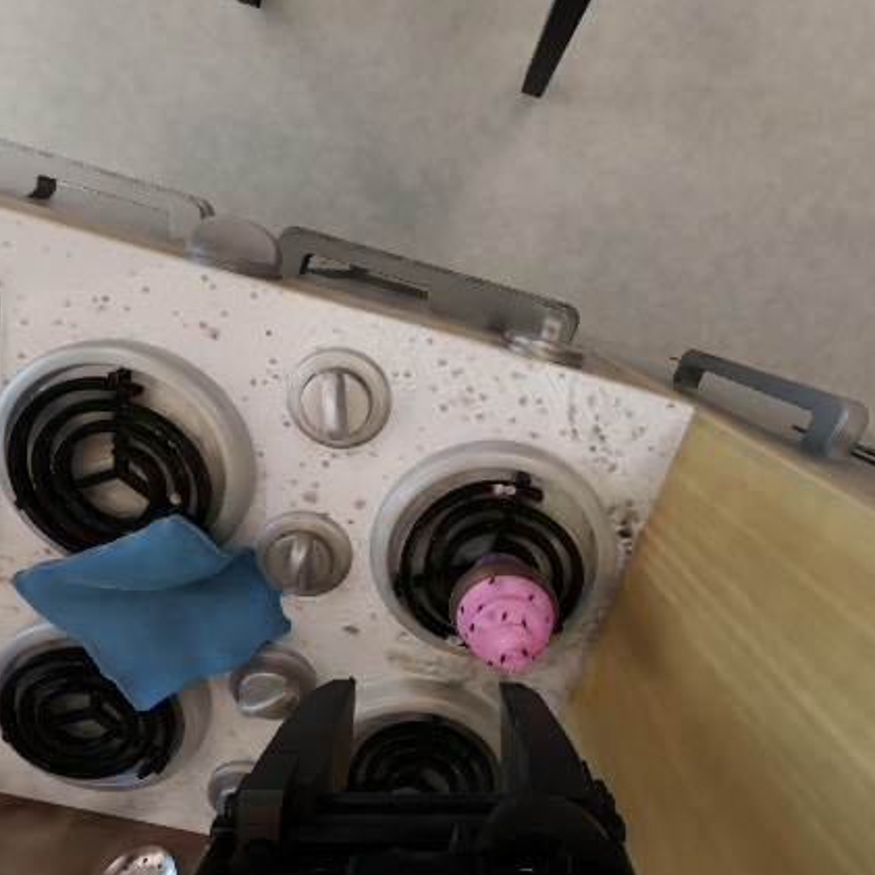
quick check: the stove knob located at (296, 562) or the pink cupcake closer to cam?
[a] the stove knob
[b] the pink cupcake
b
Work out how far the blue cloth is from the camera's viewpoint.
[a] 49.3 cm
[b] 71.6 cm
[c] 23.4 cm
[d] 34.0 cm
c
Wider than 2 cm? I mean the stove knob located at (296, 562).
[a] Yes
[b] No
a
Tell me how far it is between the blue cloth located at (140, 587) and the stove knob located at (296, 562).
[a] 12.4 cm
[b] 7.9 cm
b
